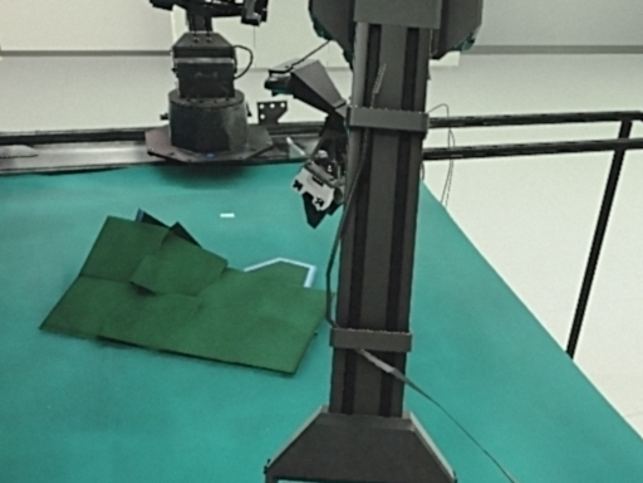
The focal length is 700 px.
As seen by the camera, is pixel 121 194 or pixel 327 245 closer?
pixel 327 245

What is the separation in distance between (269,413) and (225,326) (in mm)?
144

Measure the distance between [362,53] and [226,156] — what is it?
82.0 centimetres

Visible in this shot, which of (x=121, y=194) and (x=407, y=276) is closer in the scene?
(x=407, y=276)

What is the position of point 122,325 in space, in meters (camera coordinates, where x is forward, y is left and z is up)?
(0.803, 0.216, -0.093)

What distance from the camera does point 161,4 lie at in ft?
2.964

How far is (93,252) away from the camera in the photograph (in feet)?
2.881

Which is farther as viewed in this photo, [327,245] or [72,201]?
[72,201]

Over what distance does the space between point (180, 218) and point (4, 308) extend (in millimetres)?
288

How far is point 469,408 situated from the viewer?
70.0 cm

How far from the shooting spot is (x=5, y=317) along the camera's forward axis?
0.838 metres

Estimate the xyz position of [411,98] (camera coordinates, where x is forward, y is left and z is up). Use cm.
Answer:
(37.7, -4.9, 7.6)

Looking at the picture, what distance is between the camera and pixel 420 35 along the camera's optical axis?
37.1 cm

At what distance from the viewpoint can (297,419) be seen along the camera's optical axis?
2.253 feet

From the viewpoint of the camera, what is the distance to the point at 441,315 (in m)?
0.850

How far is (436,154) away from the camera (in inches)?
50.97

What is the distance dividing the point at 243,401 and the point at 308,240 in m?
0.349
